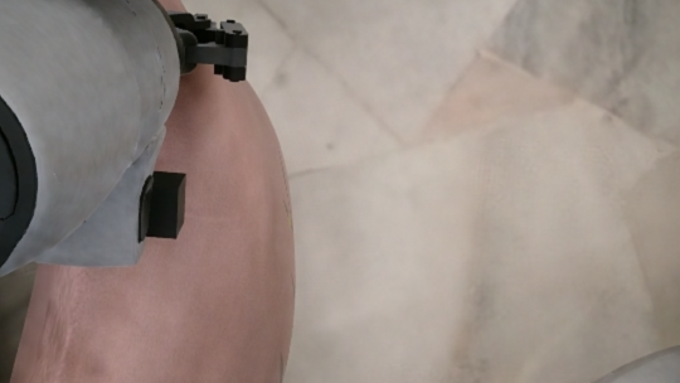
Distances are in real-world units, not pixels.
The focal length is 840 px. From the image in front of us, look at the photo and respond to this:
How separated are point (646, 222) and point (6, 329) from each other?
628 millimetres

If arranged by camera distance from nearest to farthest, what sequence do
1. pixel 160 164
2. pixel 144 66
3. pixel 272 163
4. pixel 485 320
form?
pixel 144 66 → pixel 160 164 → pixel 272 163 → pixel 485 320

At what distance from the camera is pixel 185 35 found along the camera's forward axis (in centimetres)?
42.6

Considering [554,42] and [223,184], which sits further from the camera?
[554,42]

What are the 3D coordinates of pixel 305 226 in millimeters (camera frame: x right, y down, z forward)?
(-33, 33, 808)

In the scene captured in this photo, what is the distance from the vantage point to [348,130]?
0.821 meters

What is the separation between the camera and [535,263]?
833 millimetres

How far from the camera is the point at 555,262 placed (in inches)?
32.89

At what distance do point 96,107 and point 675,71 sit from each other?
764mm

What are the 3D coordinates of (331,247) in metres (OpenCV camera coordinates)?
(-0.008, 0.054, 0.809)

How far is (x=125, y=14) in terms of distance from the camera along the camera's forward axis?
1.016 ft

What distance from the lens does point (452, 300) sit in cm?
81.9

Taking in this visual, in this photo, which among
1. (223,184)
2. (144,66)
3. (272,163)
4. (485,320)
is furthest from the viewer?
(485,320)

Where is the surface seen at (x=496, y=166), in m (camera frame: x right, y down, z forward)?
(0.157, -0.025, 0.837)

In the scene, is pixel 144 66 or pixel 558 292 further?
pixel 558 292

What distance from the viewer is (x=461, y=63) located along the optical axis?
2.762ft

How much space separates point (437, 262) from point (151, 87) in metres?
0.543

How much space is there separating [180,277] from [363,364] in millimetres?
330

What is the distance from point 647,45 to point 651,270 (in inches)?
9.12

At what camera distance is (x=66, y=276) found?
19.40 inches

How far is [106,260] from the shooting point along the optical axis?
37.1 cm

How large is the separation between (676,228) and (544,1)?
26.8cm

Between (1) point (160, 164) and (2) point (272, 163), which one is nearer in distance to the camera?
(1) point (160, 164)
